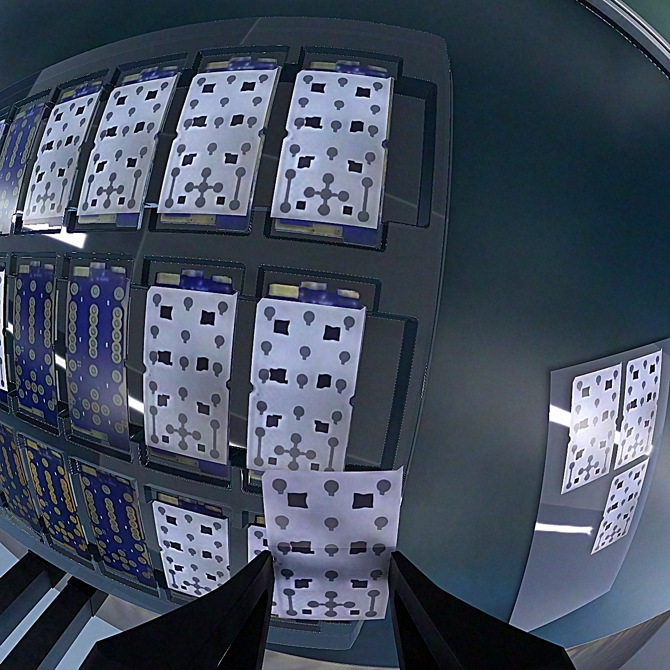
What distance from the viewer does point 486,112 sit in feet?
0.439

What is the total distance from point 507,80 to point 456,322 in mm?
148

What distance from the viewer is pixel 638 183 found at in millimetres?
136

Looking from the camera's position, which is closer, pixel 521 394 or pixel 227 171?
pixel 227 171

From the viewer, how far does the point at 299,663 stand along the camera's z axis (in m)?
1.032

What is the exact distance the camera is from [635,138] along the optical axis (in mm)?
132

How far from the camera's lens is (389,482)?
3.72 inches

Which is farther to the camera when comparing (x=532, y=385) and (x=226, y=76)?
(x=532, y=385)

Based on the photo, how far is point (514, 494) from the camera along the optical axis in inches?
6.15

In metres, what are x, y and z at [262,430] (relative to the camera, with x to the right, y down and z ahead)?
(-0.032, 0.042, 0.137)

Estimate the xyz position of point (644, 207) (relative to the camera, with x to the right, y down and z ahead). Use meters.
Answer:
(0.206, -0.085, 0.138)

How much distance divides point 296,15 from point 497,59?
0.397 feet

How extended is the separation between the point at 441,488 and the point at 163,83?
0.260 metres

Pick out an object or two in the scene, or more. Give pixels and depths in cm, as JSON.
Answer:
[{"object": "white dotted tile", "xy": [338, 553], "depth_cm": 9.5}, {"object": "backing sheet", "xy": [565, 551], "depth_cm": 15.9}, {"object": "white dotted rectangle", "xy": [185, 551], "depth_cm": 14.6}]

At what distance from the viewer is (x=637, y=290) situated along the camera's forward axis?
0.144 meters

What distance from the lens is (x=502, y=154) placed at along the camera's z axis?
0.448ft

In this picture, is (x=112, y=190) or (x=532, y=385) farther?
(x=532, y=385)

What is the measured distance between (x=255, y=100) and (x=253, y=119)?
0.011 metres
